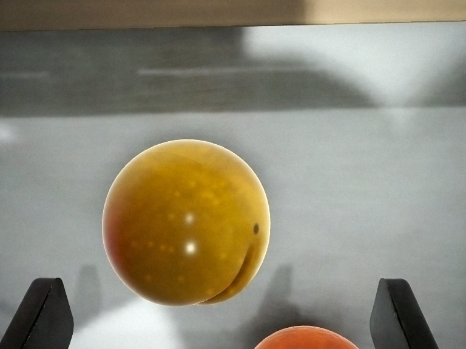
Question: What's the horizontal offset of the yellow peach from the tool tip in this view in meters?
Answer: Should be 0.018 meters left.

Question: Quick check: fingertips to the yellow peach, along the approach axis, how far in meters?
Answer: The yellow peach is 0.006 meters ahead.

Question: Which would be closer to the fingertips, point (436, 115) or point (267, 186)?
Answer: The closer one is point (267, 186).

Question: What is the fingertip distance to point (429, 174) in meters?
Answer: Distance is 0.106 meters.

